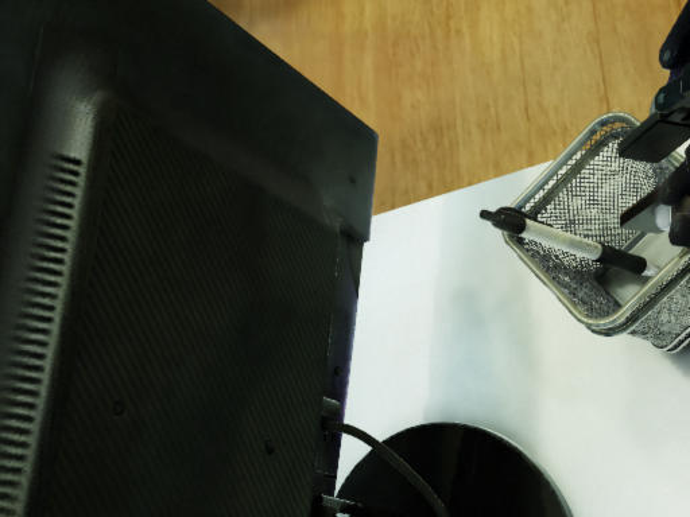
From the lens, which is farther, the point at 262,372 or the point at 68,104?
the point at 262,372

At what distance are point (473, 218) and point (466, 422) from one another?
0.154 meters

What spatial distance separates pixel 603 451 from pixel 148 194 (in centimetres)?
33.7

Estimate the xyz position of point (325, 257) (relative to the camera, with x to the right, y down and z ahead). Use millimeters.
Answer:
(-11, 0, 535)

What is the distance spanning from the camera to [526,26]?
1.671 metres

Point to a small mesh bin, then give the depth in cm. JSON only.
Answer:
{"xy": [646, 245], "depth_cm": 59.8}

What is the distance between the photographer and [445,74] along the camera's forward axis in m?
1.747

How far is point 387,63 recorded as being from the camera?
6.051 feet

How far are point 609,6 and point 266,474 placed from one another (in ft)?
4.364

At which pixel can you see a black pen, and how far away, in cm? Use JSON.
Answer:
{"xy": [557, 237], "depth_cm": 53.7}

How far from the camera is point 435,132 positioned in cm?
171.5

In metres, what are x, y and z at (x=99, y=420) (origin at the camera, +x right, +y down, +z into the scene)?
(-0.101, 0.066, 0.382)

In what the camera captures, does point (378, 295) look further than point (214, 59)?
Yes

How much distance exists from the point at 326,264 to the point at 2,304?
20.9 centimetres

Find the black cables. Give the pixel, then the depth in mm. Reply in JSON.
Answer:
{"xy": [437, 502], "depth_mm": 577}

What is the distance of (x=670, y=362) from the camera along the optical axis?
0.582 meters

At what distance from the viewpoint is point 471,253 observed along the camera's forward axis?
27.40 inches

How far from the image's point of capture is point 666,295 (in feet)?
1.590

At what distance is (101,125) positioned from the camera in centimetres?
40.7

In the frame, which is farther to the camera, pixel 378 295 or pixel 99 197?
pixel 378 295
